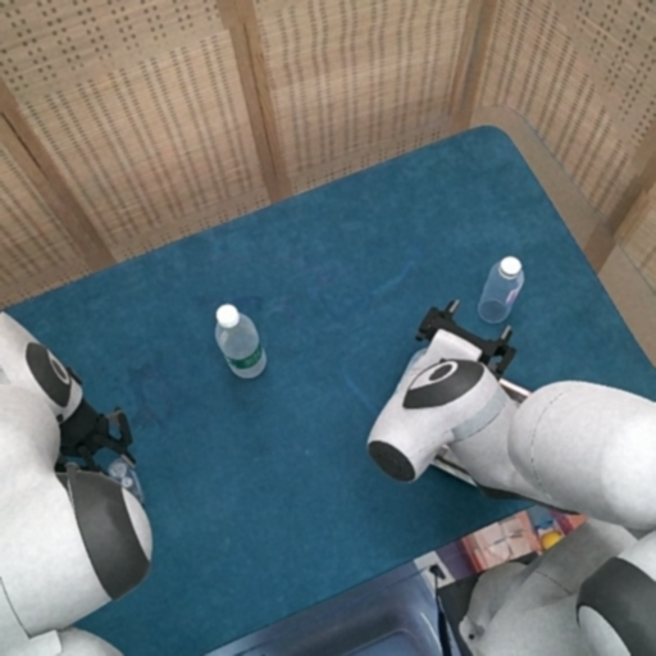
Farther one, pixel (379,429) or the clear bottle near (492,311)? clear bottle near (492,311)
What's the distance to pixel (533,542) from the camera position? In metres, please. 1.69
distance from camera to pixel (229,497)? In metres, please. 1.22
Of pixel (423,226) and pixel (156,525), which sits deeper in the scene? pixel (423,226)
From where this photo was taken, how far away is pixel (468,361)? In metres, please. 0.87
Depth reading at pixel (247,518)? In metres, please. 1.21
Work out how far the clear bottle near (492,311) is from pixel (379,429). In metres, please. 0.46
